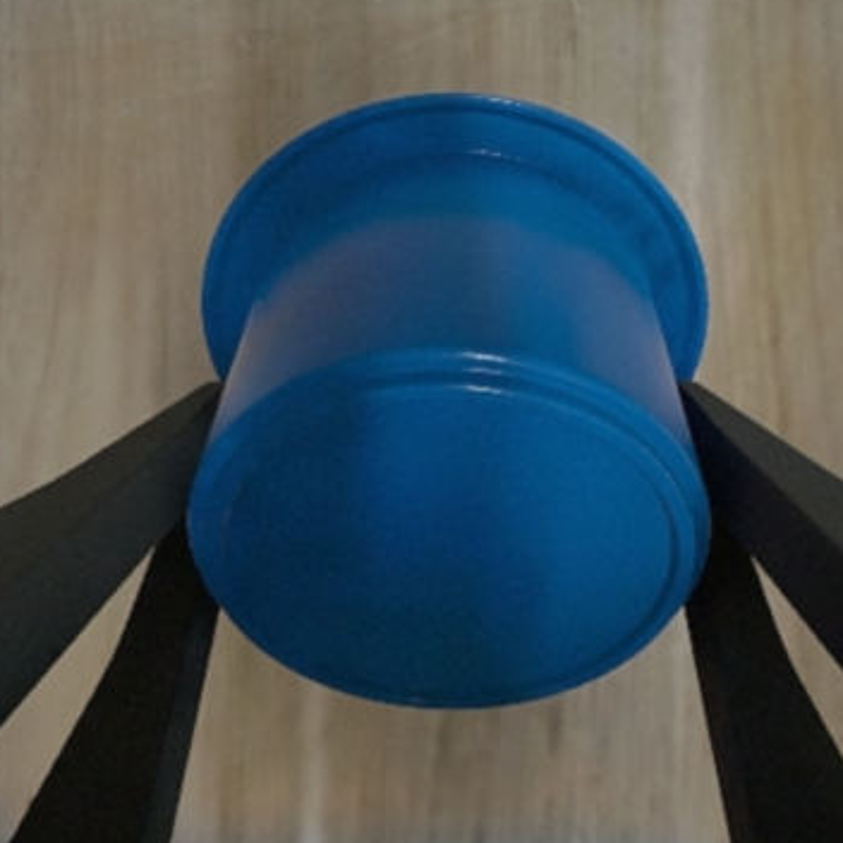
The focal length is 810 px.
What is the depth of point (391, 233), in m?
0.09
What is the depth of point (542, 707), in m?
0.24
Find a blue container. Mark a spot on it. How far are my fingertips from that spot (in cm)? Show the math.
Where the fingertips would meet: pixel (452, 416), depth: about 11.3 cm
Blue container: pixel (475, 334), depth: about 7.8 cm
Forward = object depth - fingertip depth = 7.8 - 11.3 = -3.5 cm
Right of the fingertips: about 0.3 cm
Down from the fingertips: about -1.1 cm
Distance = sqrt(forward^2 + right^2 + down^2) = sqrt((-3.5)^2 + 0.3^2 + (-1.1)^2) = 3.7 cm
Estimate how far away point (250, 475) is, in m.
0.08
